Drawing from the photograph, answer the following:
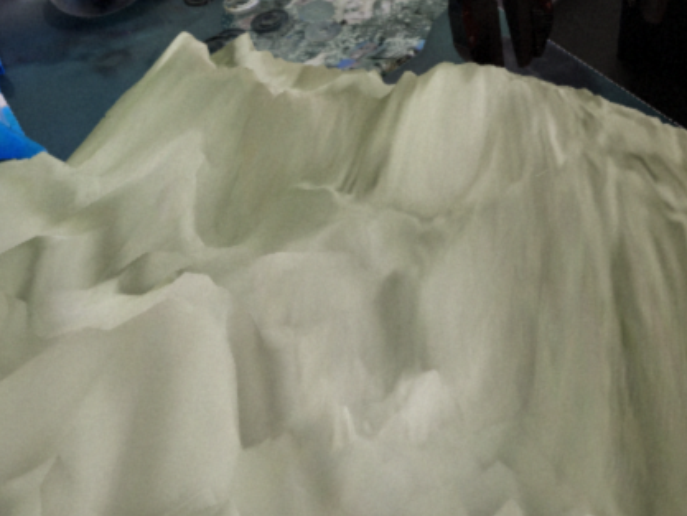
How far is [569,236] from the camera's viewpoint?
1.339 ft

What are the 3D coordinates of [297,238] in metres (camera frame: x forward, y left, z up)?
(0.436, 0.025, 0.011)

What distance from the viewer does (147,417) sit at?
30.0cm

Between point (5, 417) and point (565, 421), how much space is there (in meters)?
0.237

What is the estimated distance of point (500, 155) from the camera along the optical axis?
0.451m

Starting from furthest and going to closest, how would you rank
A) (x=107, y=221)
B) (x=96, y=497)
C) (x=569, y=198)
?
(x=107, y=221)
(x=569, y=198)
(x=96, y=497)

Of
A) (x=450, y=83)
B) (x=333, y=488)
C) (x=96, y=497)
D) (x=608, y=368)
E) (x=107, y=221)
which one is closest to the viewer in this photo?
(x=96, y=497)

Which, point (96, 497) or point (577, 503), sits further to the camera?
point (577, 503)

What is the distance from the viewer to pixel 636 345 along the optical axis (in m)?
0.373

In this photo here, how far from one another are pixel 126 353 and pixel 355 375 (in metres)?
0.102

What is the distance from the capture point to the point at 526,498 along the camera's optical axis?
0.333 meters

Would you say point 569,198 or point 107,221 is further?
point 107,221

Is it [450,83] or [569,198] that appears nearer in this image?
[569,198]

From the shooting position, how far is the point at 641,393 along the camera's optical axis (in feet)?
1.189

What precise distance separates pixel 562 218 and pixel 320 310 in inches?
5.36

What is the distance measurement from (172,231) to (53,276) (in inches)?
2.64

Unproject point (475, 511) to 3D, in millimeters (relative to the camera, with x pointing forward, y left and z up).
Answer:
(316, -52, -101)

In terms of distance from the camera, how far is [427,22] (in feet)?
3.063

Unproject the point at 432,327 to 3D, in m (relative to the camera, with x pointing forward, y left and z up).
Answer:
(0.389, -0.043, -0.034)

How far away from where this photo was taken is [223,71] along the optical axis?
551 mm

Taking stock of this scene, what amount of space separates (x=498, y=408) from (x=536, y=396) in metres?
0.021

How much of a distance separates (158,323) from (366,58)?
0.636 m

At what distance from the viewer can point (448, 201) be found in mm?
454
